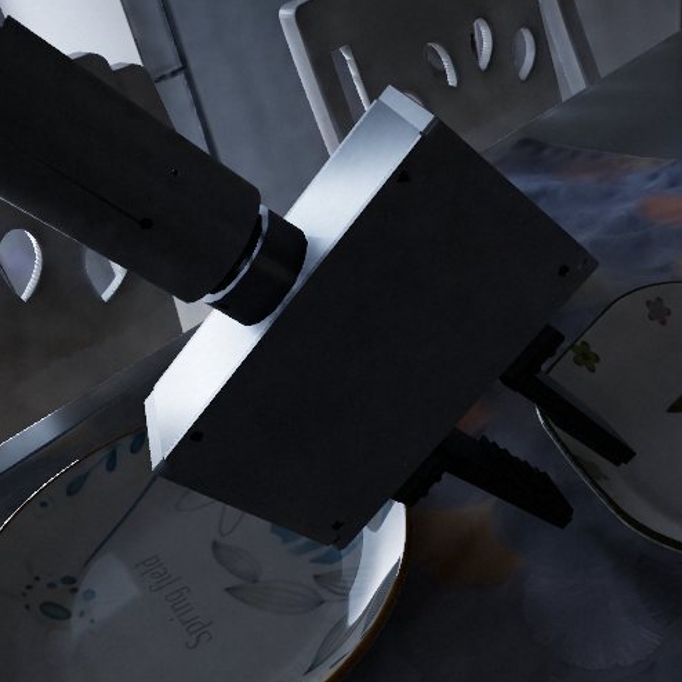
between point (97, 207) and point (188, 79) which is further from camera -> point (188, 79)
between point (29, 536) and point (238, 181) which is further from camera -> point (29, 536)
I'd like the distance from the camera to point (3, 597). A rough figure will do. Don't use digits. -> thirty-seven centimetres
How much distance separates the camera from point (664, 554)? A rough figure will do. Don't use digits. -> thirty-three centimetres
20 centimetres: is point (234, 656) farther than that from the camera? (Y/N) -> Y
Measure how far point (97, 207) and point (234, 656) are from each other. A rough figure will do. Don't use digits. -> twenty-one centimetres
